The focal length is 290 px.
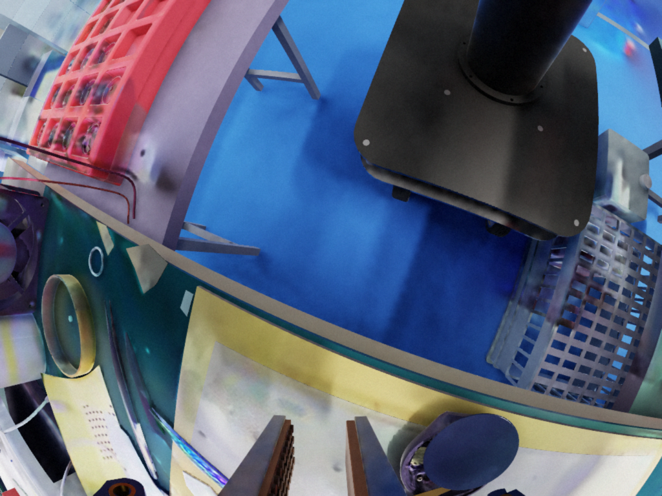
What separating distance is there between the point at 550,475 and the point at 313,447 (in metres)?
0.132

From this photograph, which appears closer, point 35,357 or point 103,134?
point 35,357

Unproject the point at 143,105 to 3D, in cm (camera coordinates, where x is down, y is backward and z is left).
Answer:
(-18.8, -30.1, 24.8)

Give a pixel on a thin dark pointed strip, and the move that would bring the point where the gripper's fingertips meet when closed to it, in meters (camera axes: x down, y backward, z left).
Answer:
(157, 427), offset (0.047, -0.055, 0.109)

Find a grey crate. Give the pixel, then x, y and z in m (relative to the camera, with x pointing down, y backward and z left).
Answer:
[620, 272], at (0.060, -0.461, -0.696)

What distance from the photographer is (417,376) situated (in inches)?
4.60

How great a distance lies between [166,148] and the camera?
11.80 inches

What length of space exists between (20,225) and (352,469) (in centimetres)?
39.2

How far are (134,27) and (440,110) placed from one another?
529 millimetres

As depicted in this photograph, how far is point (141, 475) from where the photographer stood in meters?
0.145

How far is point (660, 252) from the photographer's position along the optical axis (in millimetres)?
427

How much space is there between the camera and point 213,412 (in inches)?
5.26

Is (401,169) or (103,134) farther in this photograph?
(401,169)

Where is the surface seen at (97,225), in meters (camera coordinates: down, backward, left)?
(-0.016, -0.167, 0.171)

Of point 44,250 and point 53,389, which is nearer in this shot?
point 53,389

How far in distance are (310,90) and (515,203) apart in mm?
729

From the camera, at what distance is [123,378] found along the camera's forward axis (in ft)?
0.502

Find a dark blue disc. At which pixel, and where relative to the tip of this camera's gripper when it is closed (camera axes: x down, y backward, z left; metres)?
(485, 447), offset (0.013, -0.002, -0.068)

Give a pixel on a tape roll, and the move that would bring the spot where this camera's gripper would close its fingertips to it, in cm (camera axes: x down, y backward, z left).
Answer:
(48, 318), offset (-0.6, -8.7, 25.5)

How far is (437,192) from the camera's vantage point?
55.9cm

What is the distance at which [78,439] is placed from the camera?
14.9 cm
